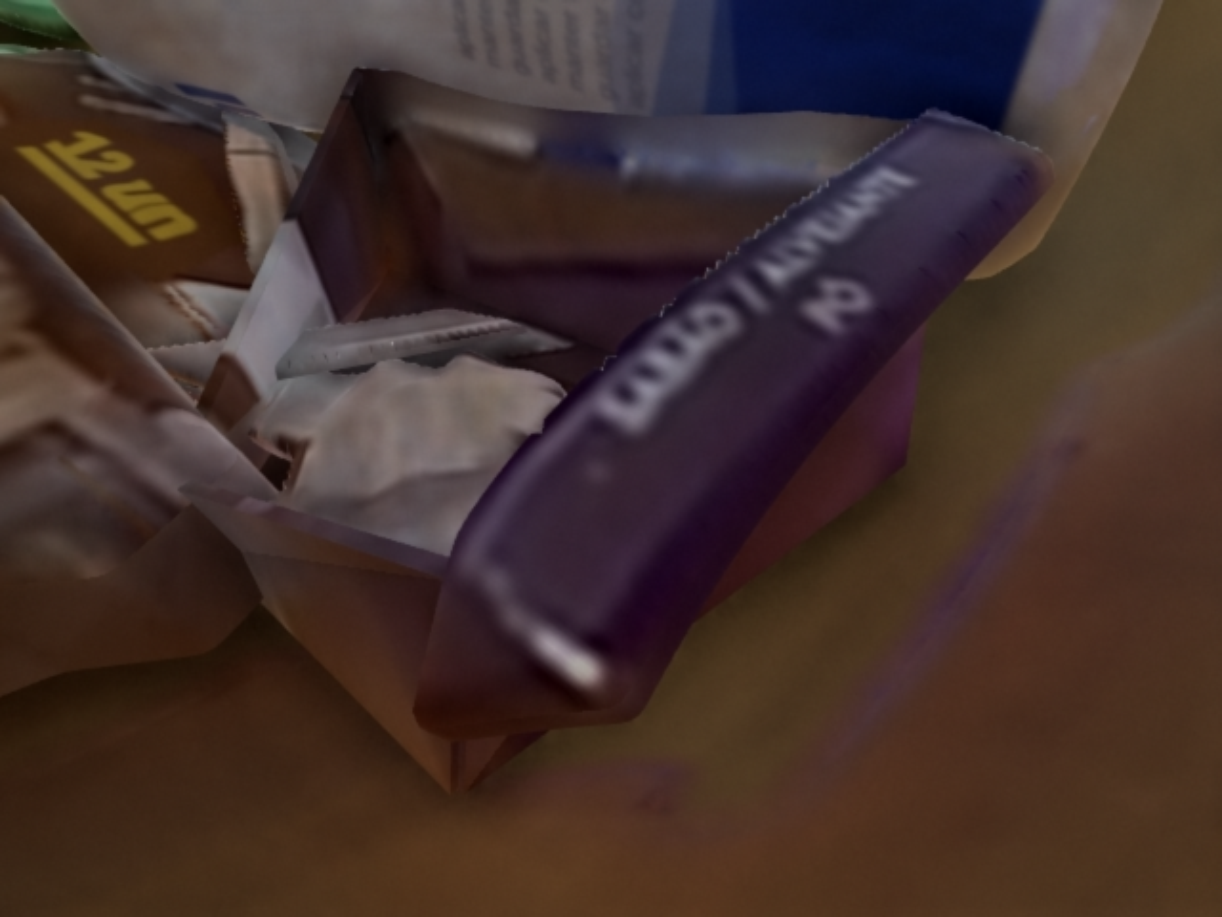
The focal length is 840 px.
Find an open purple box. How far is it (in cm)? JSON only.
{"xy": [739, 293], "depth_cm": 7.1}
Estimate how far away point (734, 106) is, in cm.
11.3
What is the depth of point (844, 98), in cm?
10.4
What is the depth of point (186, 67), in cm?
15.4
